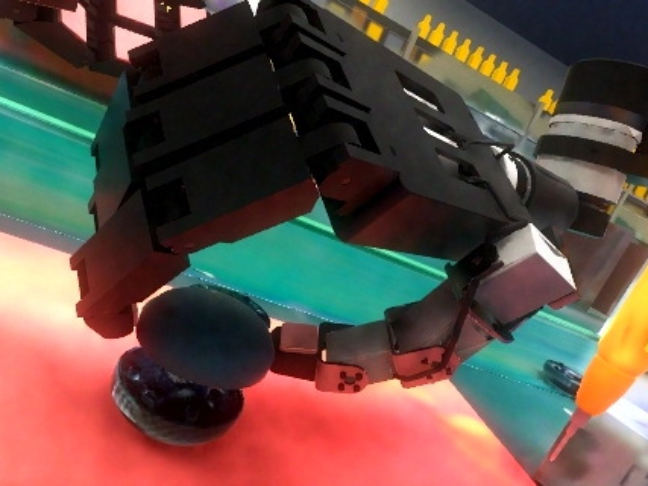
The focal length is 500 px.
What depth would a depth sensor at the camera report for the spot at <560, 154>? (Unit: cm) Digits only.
39.4
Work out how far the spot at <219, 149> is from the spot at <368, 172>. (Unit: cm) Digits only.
5.5
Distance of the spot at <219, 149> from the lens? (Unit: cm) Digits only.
18.1
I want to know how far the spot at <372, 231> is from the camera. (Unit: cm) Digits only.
20.7
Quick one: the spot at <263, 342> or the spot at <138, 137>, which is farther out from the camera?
spot at <263, 342>
